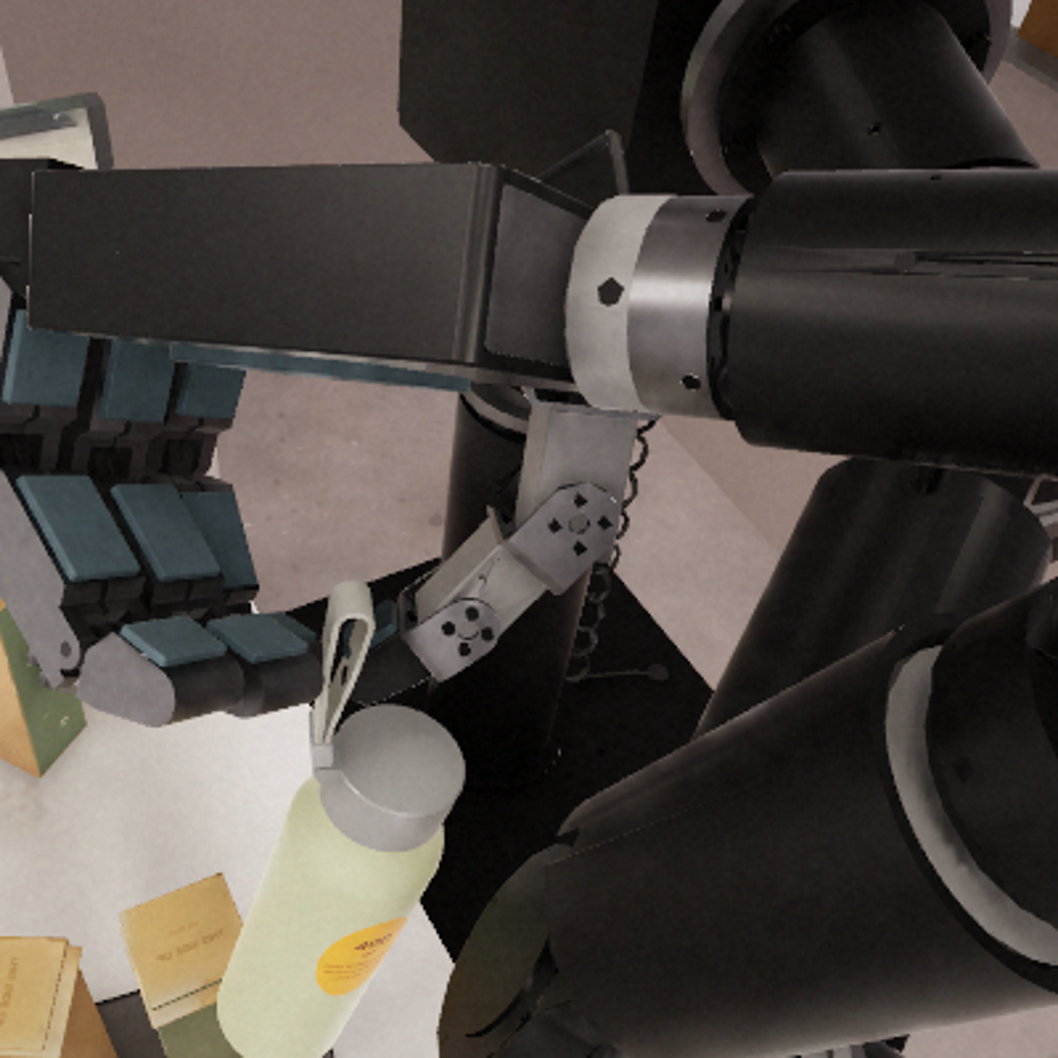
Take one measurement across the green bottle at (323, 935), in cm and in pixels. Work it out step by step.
Real size ~ 5.5 cm
Edge pixels: (251, 906), (383, 960)
Size in the image = sqrt((383 - 251)**2 + (960 - 906)**2) = 143 px
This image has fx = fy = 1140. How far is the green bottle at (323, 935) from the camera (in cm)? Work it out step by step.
Depth = focal length * real size / size in the image = 1140 * 5.5 / 143 = 43.8 cm
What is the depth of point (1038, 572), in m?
0.372
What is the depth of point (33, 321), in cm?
25.4
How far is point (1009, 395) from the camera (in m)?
0.178
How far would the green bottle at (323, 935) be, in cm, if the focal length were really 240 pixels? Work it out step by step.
Depth = focal length * real size / size in the image = 240 * 5.5 / 143 = 9.2 cm
